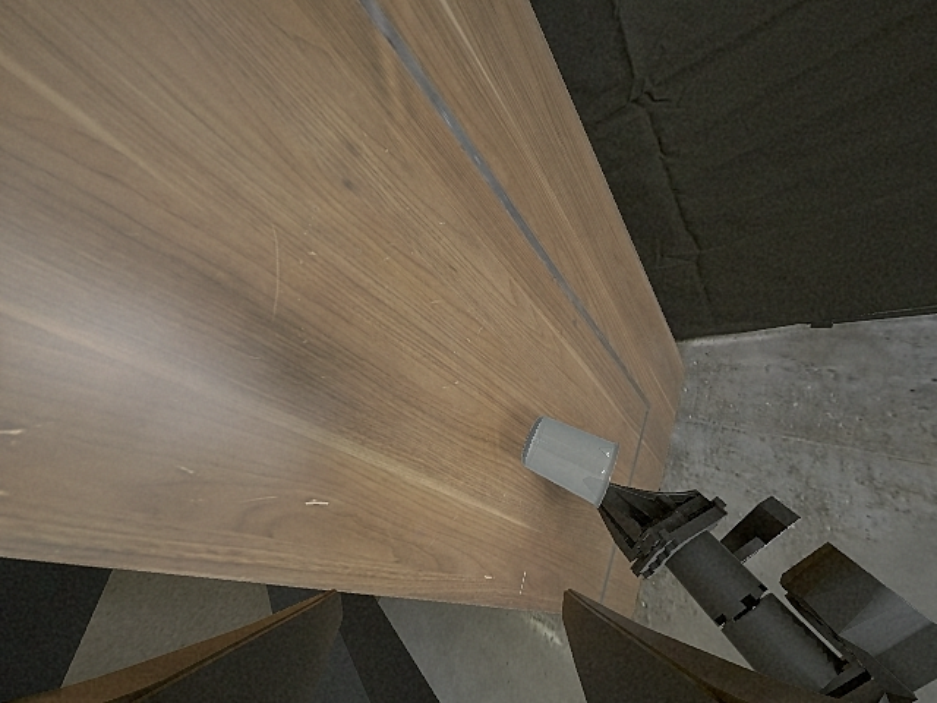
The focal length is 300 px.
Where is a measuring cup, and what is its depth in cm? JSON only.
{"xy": [574, 469], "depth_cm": 32.1}
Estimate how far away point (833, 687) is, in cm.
21.3
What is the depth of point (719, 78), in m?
0.48
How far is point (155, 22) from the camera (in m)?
0.19
